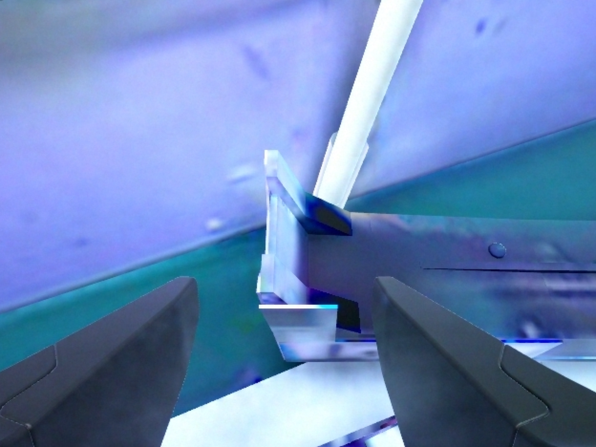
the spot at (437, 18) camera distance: 13.2cm
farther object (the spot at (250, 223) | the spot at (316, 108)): the spot at (250, 223)
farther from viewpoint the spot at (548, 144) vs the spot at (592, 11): the spot at (548, 144)
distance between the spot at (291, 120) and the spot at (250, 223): 5.1cm
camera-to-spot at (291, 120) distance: 14.1cm
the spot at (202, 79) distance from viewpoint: 11.8cm
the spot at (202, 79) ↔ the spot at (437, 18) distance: 8.0cm
